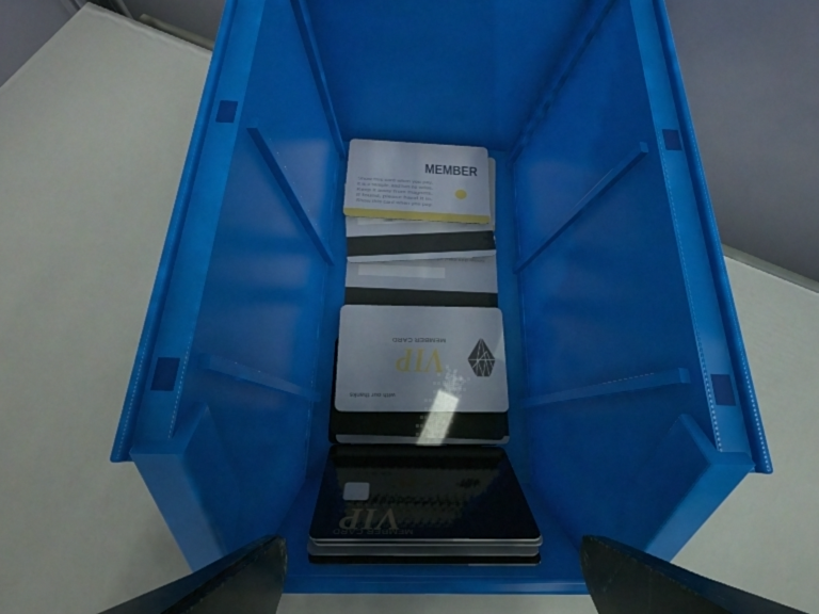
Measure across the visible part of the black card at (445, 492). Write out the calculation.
Physical span ≈ 8.5 cm
Edge pixels: (319, 492), (523, 492)
Span in the image = 523 - 319 = 204 px
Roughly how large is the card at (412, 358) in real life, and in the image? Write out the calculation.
Physical span ≈ 8.5 cm
Edge pixels: (338, 358), (505, 358)
Span in the image = 505 - 338 = 167 px
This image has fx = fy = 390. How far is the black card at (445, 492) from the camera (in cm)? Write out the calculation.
Distance = focal length · physical span / span in the image = 390 · 8.5 / 204 = 16.2 cm
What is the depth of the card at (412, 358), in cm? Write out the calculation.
Distance = focal length · physical span / span in the image = 390 · 8.5 / 167 = 19.9 cm
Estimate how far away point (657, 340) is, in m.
0.12
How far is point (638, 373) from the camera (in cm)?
12.5
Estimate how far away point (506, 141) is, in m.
0.24
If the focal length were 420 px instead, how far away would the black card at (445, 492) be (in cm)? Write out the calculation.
Distance = focal length · physical span / span in the image = 420 · 8.5 / 204 = 17.5 cm
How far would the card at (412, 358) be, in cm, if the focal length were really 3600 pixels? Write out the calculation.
Distance = focal length · physical span / span in the image = 3600 · 8.5 / 167 = 183.2 cm
